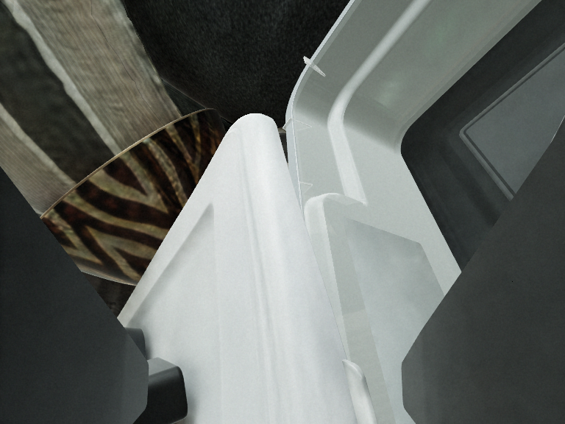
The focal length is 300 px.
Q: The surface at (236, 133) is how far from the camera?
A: Judging by eye, the surface at (236, 133) is 7.5 inches from the camera.
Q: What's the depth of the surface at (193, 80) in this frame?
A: The picture puts the surface at (193, 80) at a depth of 16.9 inches.
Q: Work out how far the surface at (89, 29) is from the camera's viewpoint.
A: Measured from the camera, the surface at (89, 29) is 12.5 inches away.
